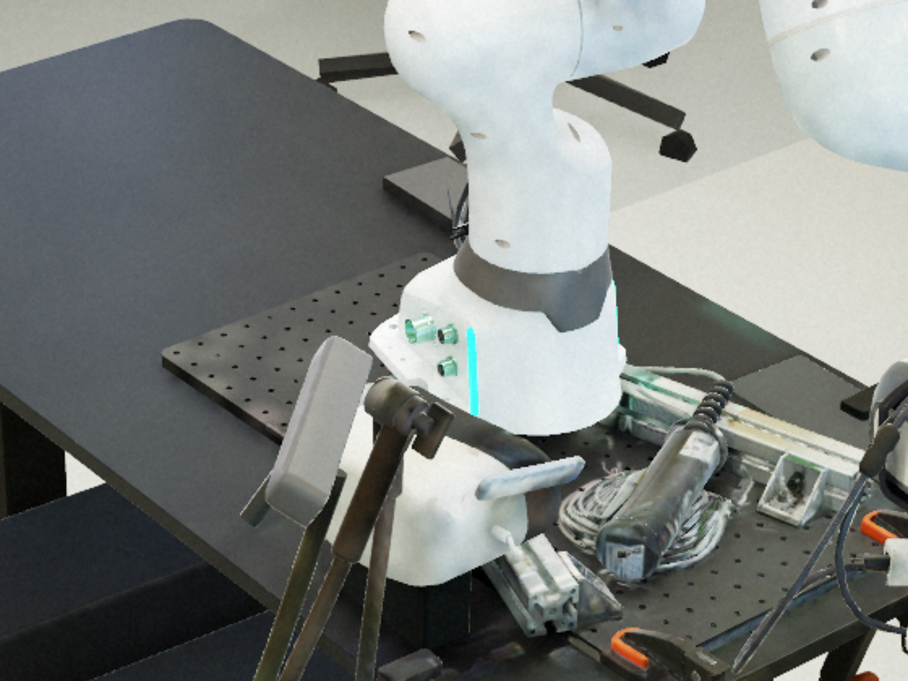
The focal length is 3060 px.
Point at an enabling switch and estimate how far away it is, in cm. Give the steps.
Location: (628, 514)
Endpoints: (653, 460), (719, 539)
Apparent span = sqrt((719 - 653)^2 + (539 - 460)^2) = 103 px
Physical span ≈ 8.2 cm
Distance from the camera = focal length * physical span / apparent span = 3060 * 8.2 / 103 = 243.6 cm
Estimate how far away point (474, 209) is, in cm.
237.3
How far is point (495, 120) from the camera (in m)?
2.280
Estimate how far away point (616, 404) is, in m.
2.465
